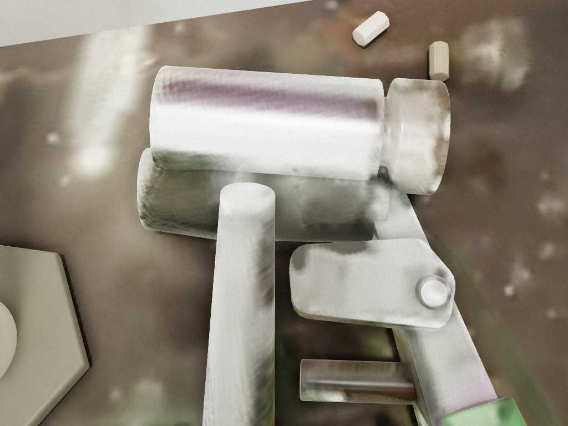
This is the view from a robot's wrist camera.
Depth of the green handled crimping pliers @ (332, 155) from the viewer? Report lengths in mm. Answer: 113 mm
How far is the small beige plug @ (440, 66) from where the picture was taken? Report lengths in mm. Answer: 150 mm
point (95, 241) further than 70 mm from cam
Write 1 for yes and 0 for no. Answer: 1
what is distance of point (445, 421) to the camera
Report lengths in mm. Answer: 103 mm
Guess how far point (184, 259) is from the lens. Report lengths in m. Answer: 0.134 m
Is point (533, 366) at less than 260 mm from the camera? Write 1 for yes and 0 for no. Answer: 1
